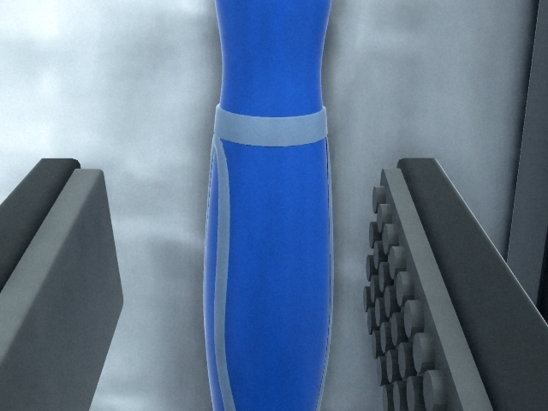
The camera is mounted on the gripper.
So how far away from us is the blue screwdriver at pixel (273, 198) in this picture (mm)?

88 mm

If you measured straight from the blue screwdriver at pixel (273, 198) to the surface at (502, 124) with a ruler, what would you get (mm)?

42 mm

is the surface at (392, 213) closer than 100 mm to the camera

yes

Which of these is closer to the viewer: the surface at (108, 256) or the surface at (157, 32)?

the surface at (108, 256)

